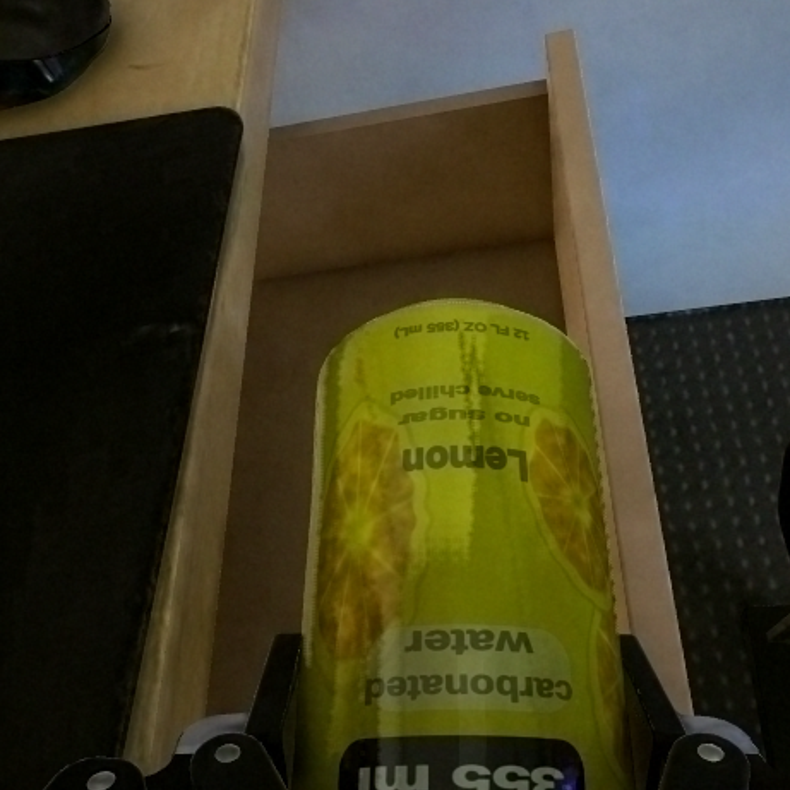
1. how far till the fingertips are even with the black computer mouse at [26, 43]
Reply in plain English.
16.3 cm ahead.
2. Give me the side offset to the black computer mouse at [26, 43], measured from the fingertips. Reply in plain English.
Roughly 15.0 cm to the left.
